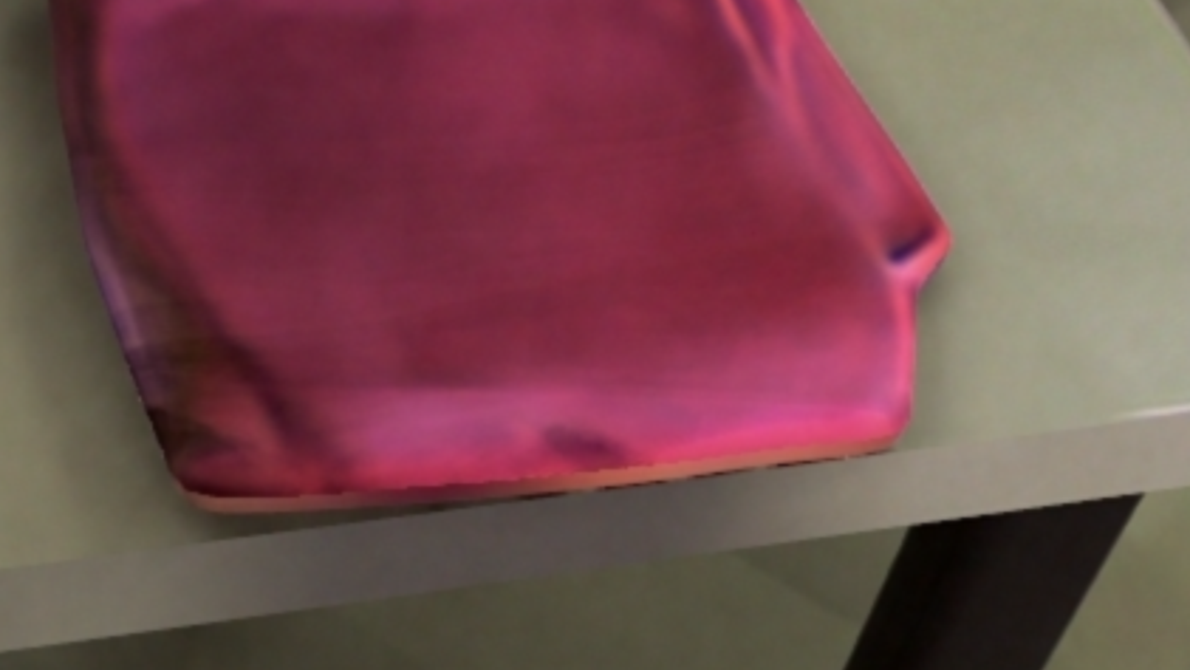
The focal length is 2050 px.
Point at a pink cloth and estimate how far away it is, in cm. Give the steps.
Position in the image: (433, 182)
Edges: (82, 231), (912, 167)
Apparent span = √((912 - 82)² + (231 - 167)²) = 832 px
Real span ≈ 16.5 cm
Distance from the camera = focal length × real span / apparent span = 2050 × 16.5 / 832 = 40.7 cm
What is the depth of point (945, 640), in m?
0.532
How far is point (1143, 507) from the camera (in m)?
1.345
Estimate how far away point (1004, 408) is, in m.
0.387
